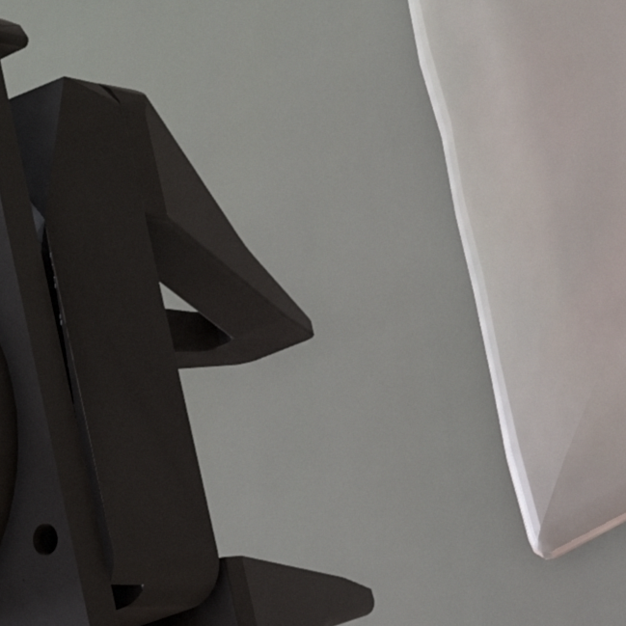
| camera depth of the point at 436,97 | 58.2 centimetres. |
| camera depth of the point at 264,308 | 51.2 centimetres. |
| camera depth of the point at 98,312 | 45.2 centimetres. |
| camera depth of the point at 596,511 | 53.7 centimetres. |
